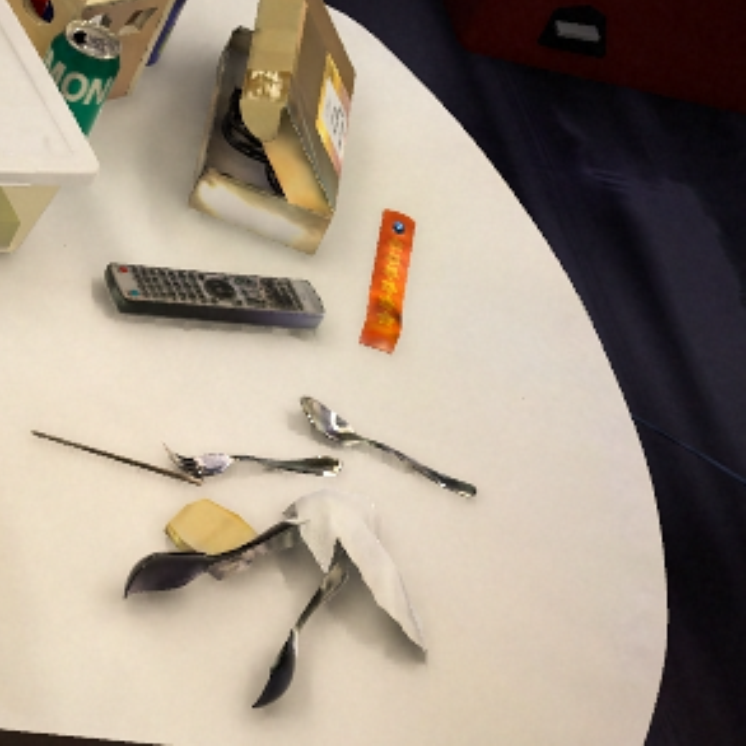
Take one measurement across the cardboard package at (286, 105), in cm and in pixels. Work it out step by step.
True size ≈ 13.2 cm
Edges: (211, 89), (348, 119)
Size in the image = √((348 − 211)² + (119 − 89)²) = 140 px
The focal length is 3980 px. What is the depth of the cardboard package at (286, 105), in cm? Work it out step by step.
Depth = focal length × true size / size in the image = 3980 × 13.2 / 140 = 375.3 cm
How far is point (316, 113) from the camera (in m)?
3.624
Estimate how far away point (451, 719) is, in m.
3.169
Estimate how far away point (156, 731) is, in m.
3.037
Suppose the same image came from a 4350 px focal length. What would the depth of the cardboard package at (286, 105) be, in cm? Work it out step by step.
Depth = focal length × true size / size in the image = 4350 × 13.2 / 140 = 410.1 cm
